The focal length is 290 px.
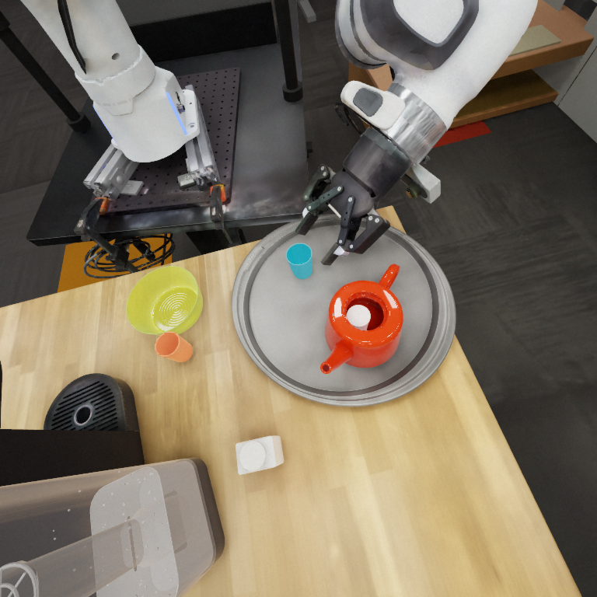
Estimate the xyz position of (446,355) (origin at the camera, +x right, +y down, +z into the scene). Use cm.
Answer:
(21.2, 8.2, 41.6)

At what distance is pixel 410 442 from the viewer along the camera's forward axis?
1.235 feet

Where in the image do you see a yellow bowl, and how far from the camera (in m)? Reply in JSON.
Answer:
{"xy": [180, 293], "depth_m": 0.517}

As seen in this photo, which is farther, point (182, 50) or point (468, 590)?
point (182, 50)

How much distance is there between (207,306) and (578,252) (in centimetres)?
153.8

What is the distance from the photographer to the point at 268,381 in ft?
1.422

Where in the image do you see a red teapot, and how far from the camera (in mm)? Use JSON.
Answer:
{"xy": [369, 353], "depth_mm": 368}

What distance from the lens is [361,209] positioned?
391 mm

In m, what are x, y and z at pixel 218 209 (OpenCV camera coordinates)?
(-0.146, -0.162, 0.528)

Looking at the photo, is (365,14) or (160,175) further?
(160,175)

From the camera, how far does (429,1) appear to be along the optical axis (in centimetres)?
25.9

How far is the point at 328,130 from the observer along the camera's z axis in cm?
175.8

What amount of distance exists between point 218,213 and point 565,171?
174.9 cm

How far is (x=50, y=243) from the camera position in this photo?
0.620 metres

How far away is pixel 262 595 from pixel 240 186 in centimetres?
63.3

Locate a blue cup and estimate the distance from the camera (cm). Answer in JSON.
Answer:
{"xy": [298, 251], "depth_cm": 48.0}

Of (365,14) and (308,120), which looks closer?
(365,14)

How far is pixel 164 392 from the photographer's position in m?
0.447

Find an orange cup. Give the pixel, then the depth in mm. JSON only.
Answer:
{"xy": [167, 340], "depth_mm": 446}

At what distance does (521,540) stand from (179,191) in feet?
2.443

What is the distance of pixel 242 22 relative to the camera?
2.529 ft
